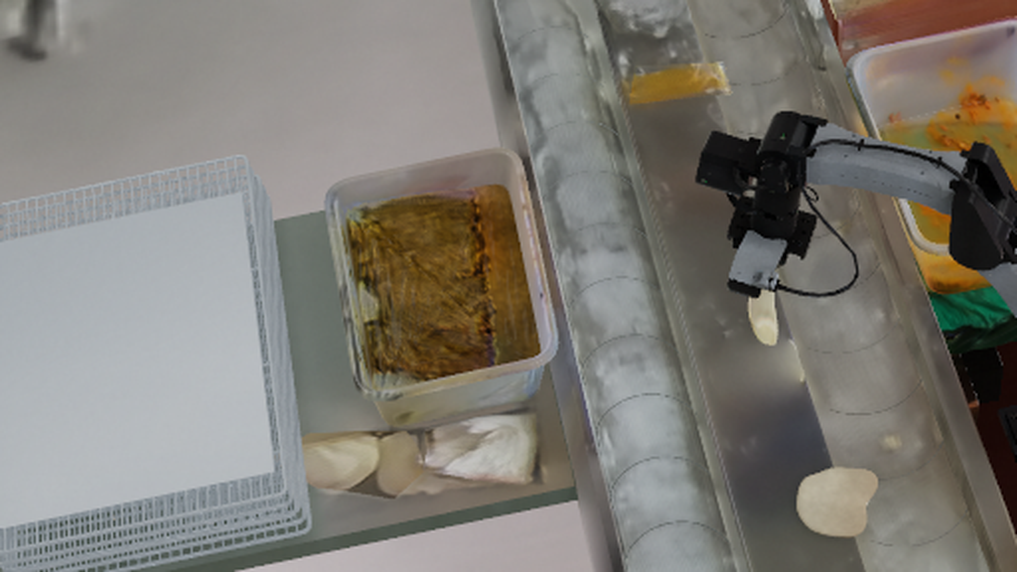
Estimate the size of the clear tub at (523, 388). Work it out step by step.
Real size: about 27.8 cm
Edges: (341, 307), (543, 267)
Size in pixels = sqrt((543 - 341)^2 + (307 - 267)^2) = 206 px
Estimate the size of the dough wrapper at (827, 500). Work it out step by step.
Real size: about 8.6 cm
Edges: (796, 498), (865, 504)
Size in pixels = sqrt((865 - 796)^2 + (504 - 498)^2) = 69 px
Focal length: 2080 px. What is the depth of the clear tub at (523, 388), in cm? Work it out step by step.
Distance = focal length * real size / size in pixels = 2080 * 27.8 / 206 = 280.7 cm
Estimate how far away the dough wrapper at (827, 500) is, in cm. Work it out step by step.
Distance = focal length * real size / size in pixels = 2080 * 8.6 / 69 = 259.2 cm
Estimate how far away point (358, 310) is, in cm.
285.4
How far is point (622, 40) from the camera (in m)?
3.147
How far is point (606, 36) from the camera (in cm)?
315.7
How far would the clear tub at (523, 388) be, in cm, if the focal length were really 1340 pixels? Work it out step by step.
Distance = focal length * real size / size in pixels = 1340 * 27.8 / 206 = 180.8 cm
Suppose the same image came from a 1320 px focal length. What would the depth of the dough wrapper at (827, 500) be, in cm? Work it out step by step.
Distance = focal length * real size / size in pixels = 1320 * 8.6 / 69 = 164.5 cm
